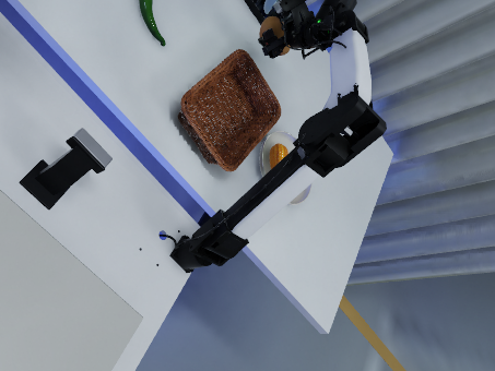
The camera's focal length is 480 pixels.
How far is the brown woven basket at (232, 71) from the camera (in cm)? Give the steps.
Physical span ≈ 19.4 cm
Opposite edges: (202, 78), (258, 142)
Apparent span = √((258 - 202)² + (142 - 78)²) = 85 px
Distance = focal length × physical span / apparent span = 480 × 19.4 / 85 = 109.6 cm
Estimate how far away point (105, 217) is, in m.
0.879
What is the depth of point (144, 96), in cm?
98.5
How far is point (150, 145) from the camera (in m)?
0.978
